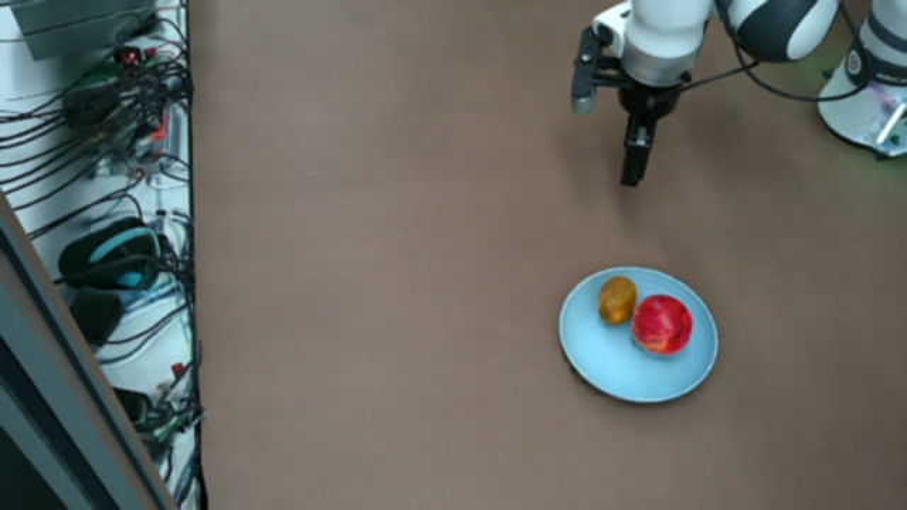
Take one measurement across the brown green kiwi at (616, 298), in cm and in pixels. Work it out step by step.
Physical size ≈ 6.6 cm
Opposite edges: (608, 324), (624, 276)
Size in the image = √((624 - 608)² + (324 - 276)²) = 51 px
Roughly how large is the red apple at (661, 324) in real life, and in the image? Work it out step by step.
Physical size ≈ 7.4 cm
Opposite edges: (635, 311), (688, 338)
Size in the image = √((688 - 635)² + (338 - 311)²) = 59 px
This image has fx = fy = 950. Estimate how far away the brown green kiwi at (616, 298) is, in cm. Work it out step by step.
Distance from the camera = focal length · physical size / size in the image = 950 · 6.6 / 51 = 122.9 cm
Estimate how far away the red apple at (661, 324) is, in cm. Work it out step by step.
Distance from the camera = focal length · physical size / size in the image = 950 · 7.4 / 59 = 119.2 cm
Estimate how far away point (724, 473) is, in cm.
110.9
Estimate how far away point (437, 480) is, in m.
1.099
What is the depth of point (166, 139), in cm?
138.1
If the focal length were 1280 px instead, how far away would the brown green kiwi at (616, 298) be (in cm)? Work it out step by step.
Distance from the camera = focal length · physical size / size in the image = 1280 · 6.6 / 51 = 165.6 cm
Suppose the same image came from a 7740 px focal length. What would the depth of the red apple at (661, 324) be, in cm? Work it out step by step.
Distance from the camera = focal length · physical size / size in the image = 7740 · 7.4 / 59 = 970.8 cm
